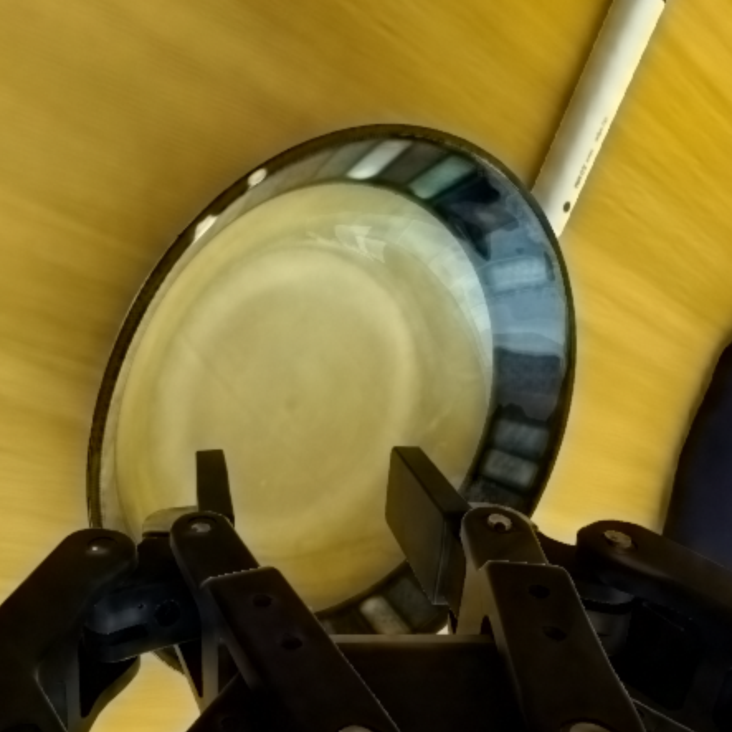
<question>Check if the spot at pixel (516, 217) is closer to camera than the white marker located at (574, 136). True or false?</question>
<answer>True.</answer>
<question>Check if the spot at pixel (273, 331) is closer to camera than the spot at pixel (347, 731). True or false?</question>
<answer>False.</answer>
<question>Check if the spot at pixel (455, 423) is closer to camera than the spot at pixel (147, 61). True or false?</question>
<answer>False.</answer>
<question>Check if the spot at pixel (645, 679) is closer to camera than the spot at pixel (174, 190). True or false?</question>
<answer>True.</answer>
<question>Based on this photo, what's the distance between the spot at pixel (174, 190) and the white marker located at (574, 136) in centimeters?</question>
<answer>Measured in 3D, the distance from the spot at pixel (174, 190) to the white marker located at (574, 136) is 19.0 cm.</answer>
